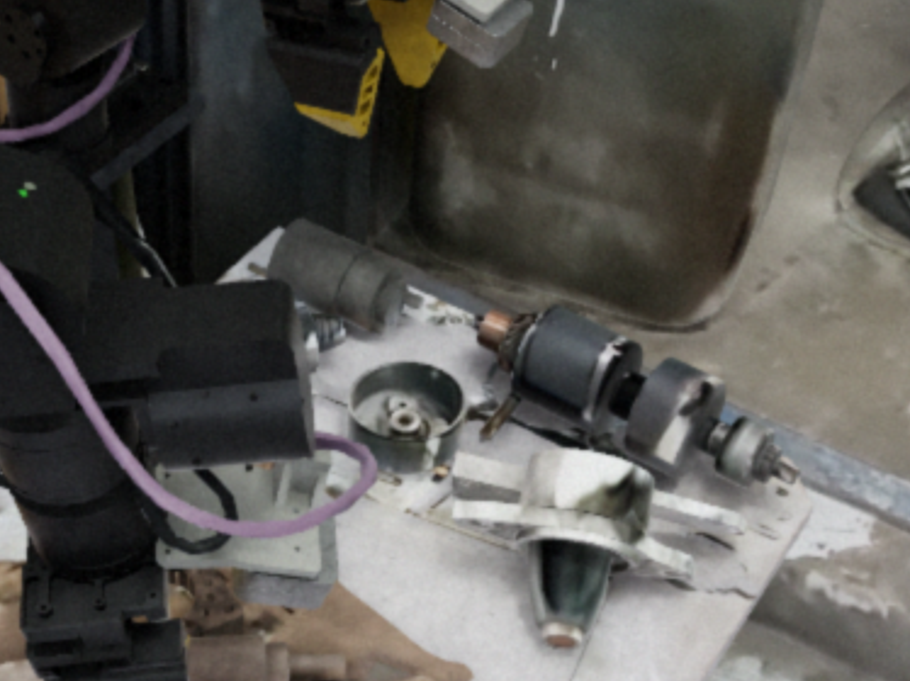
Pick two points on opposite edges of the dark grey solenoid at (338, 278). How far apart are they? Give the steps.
Actual size ≈ 8.6 cm
Edges: (275, 247), (401, 309)
Size in pixels = sqrt((401 - 275)^2 + (309 - 247)^2) = 140 px
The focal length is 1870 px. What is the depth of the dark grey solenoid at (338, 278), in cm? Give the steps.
Distance from the camera = focal length * actual size / size in pixels = 1870 * 8.6 / 140 = 114.9 cm
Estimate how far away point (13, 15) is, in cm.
112.4
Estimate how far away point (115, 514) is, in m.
0.761
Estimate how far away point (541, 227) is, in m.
1.732
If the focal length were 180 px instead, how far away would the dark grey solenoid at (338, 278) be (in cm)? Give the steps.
Distance from the camera = focal length * actual size / size in pixels = 180 * 8.6 / 140 = 11.1 cm
